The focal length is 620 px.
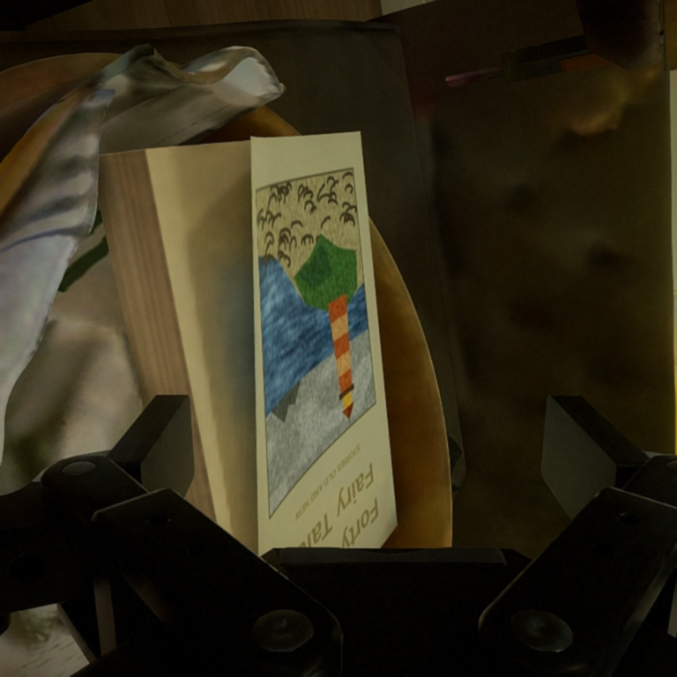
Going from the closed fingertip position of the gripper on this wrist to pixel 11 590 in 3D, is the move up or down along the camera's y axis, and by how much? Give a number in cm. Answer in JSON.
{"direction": "down", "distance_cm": 2.0}

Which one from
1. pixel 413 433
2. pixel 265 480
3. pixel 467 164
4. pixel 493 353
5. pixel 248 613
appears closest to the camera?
pixel 248 613

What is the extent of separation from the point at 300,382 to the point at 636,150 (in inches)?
25.35

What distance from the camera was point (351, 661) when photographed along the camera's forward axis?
2.59 inches

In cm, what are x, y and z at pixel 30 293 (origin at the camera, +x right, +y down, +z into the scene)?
(-7.7, -1.1, 15.5)

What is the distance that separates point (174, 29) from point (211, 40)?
0.038m

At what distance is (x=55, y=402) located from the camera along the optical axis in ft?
0.623

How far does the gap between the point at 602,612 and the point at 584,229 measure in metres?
0.772

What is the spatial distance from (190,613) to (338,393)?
7.86 inches

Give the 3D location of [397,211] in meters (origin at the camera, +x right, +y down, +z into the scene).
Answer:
(0.067, -0.145, 0.711)

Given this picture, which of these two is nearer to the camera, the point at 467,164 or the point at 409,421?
the point at 409,421

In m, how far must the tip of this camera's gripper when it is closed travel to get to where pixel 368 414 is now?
0.129

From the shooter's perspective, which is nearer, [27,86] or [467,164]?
[27,86]

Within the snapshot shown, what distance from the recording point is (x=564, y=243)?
2.562ft

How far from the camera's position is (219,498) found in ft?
0.660

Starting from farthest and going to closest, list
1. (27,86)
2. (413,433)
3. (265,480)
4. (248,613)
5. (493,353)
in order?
1. (493,353)
2. (413,433)
3. (265,480)
4. (27,86)
5. (248,613)

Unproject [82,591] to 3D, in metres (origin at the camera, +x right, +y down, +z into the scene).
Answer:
(-0.042, 0.042, 0.103)

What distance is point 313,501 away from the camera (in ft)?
0.812

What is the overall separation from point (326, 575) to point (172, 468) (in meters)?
0.062

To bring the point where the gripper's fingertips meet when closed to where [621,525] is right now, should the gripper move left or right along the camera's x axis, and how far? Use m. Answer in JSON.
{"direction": "right", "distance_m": 0.029}

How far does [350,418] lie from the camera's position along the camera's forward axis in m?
0.275

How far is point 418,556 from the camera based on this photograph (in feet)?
0.272

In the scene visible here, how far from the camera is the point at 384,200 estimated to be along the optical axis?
0.680m

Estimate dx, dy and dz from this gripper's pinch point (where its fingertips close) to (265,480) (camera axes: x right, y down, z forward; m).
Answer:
(-0.031, 0.027, 0.042)

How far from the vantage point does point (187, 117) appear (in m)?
0.236

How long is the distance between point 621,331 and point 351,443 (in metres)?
0.637
